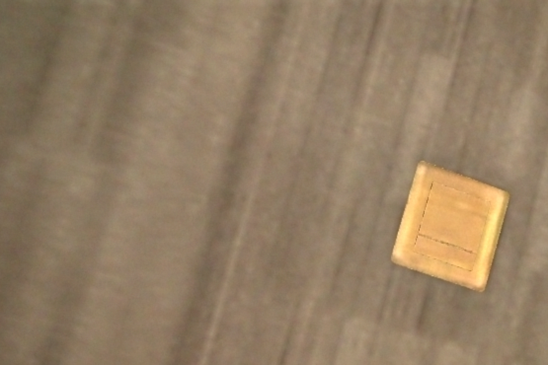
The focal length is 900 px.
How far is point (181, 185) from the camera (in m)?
0.94
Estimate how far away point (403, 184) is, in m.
1.01
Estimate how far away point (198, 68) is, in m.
0.95
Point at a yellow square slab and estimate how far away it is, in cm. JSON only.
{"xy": [496, 198], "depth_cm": 104.3}
